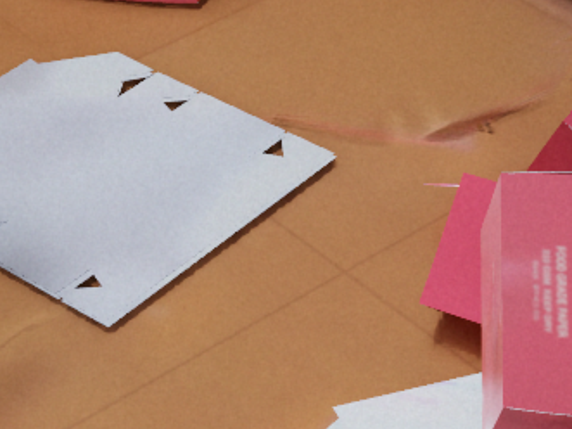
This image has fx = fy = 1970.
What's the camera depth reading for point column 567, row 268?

134 centimetres

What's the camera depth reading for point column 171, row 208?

175 centimetres

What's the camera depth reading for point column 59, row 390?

159 centimetres

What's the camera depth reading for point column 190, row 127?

184 centimetres

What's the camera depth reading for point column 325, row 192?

176 centimetres

